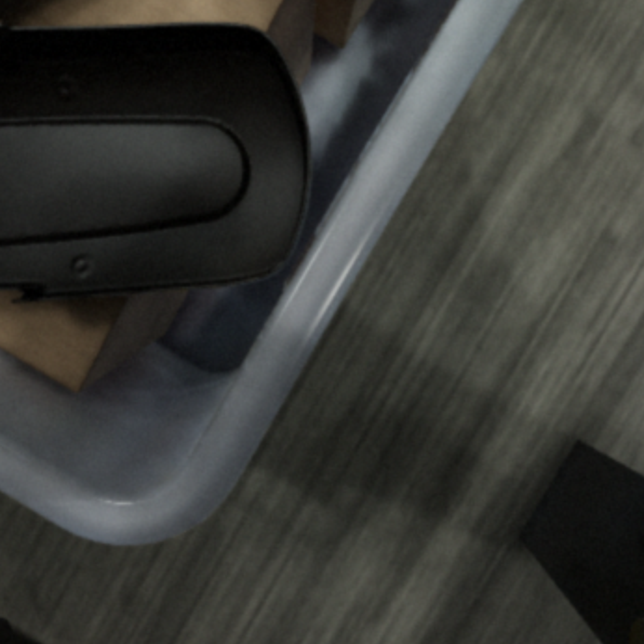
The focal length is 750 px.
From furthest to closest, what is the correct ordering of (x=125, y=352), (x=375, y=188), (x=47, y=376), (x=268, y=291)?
(x=268, y=291), (x=125, y=352), (x=47, y=376), (x=375, y=188)

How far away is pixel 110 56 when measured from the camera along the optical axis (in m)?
0.44

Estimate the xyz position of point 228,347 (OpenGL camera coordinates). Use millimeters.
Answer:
(-85, -23, -678)

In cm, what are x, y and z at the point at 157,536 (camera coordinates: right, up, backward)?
(-8.3, -10.9, -37.4)

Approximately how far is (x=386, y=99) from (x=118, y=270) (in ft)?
1.08

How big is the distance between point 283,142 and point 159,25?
3.59 inches

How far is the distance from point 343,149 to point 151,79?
260mm

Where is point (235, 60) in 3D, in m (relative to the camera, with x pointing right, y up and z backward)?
(-0.049, 0.148, -0.435)

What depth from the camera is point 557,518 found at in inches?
32.35

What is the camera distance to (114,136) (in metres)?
0.45

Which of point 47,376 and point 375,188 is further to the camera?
point 47,376

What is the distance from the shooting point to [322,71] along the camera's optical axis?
0.67m

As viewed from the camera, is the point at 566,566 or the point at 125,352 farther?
the point at 566,566

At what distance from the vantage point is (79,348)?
46.6 centimetres

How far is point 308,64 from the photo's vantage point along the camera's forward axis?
2.118 feet

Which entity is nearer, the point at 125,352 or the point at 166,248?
the point at 166,248

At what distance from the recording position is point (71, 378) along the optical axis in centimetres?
46.8

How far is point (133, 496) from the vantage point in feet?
1.24

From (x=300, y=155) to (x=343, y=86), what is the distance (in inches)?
9.99

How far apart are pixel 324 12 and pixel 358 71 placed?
0.08 metres

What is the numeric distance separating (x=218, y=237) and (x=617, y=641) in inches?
17.91

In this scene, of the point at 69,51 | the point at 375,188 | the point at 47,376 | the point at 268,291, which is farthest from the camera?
the point at 268,291

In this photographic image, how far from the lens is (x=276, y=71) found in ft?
1.43
